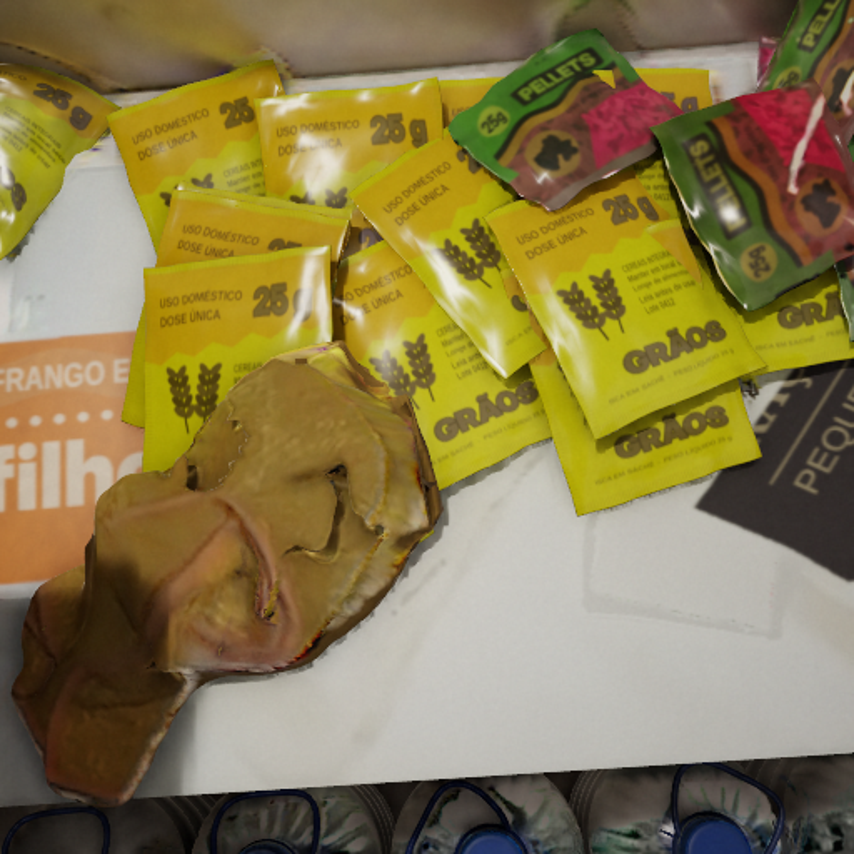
Q: longest dimension the brown cloth
Measure in metres.
A: 0.196
Q: What gripper opening do I need for the brown cloth (metres)?
A: 0.096
